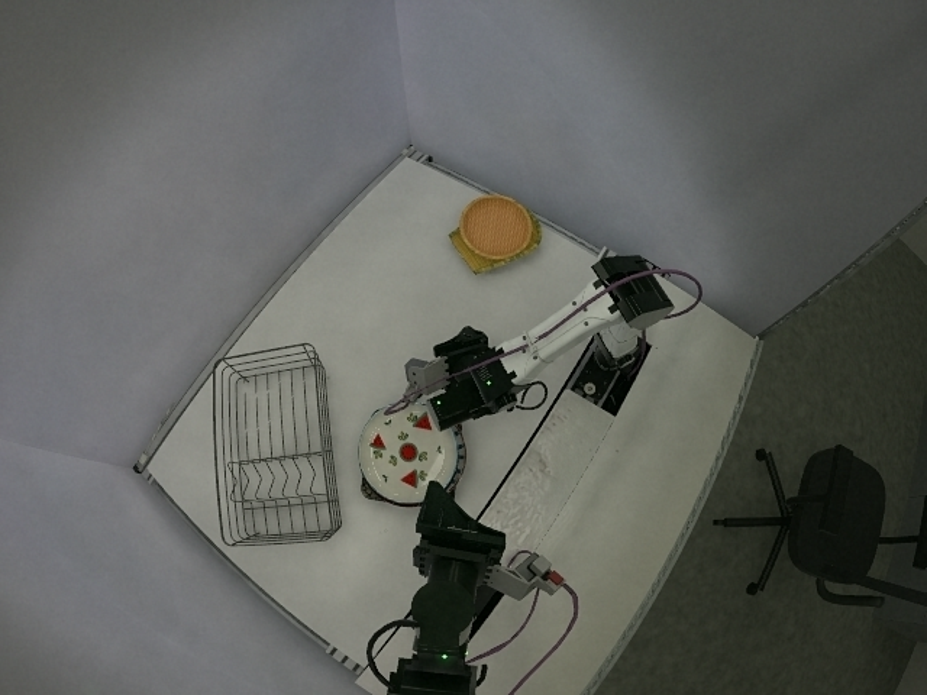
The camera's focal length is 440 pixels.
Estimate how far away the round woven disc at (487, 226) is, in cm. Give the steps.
Actual size ≈ 18.0 cm
Edges: (459, 226), (532, 226)
Size in the image = 532 - 459 = 73 px
Depth = focal length · actual size / size in the image = 440 · 18.0 / 73 = 108.5 cm
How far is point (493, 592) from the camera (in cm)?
79.1
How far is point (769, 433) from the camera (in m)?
1.650
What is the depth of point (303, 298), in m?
1.036
